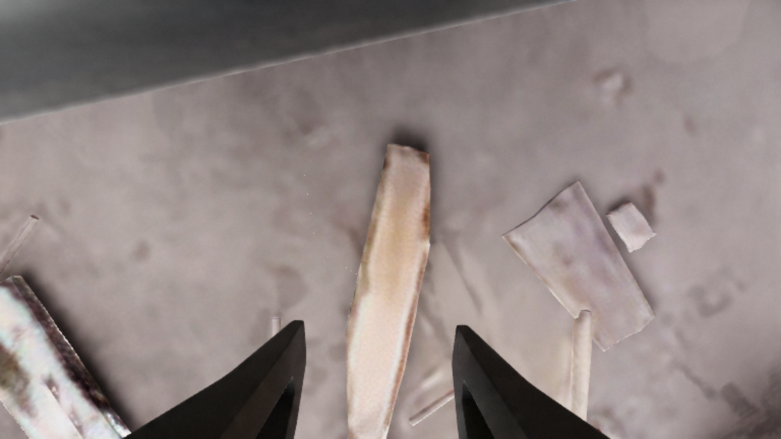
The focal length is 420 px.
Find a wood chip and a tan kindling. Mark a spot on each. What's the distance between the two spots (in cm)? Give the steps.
Wood chip: pixel (616, 299), depth ≈ 15.3 cm
Tan kindling: pixel (404, 171), depth ≈ 14.7 cm
Difference in the image plane ≈ 9.1 cm
Depth difference = 15.3 - 14.7 = 0.6 cm
Straight-line distance = √(difference in the image plane² + depth difference²) = √(9.1² + 0.6²) = 9.1 cm
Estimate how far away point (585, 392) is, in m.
0.147
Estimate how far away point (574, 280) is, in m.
0.153
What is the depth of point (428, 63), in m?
0.152
